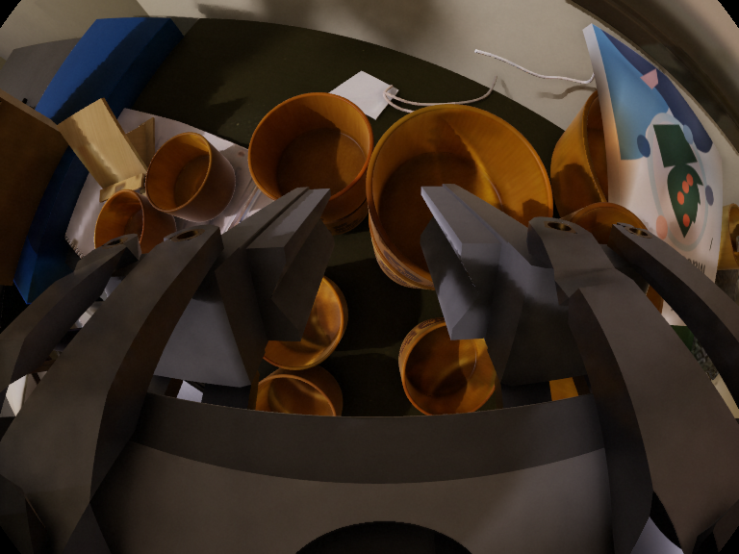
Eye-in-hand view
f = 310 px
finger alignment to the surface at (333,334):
left by 0.040 meters / down by 0.147 meters
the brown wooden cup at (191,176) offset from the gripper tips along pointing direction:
0.196 meters
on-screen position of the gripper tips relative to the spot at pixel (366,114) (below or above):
below
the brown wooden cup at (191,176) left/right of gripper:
left
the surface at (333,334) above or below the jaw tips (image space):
below
